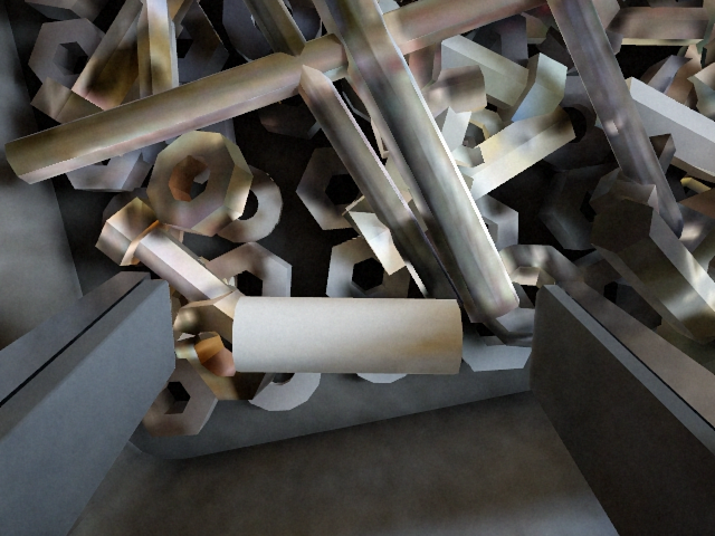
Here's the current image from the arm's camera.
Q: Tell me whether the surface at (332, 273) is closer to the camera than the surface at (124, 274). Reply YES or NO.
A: NO.
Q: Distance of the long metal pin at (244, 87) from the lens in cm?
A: 8.9
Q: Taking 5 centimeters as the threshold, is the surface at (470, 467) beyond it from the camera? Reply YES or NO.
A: YES.
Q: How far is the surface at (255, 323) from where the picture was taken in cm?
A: 8.0
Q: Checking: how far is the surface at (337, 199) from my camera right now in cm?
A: 11.2
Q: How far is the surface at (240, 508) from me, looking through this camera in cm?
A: 9.5
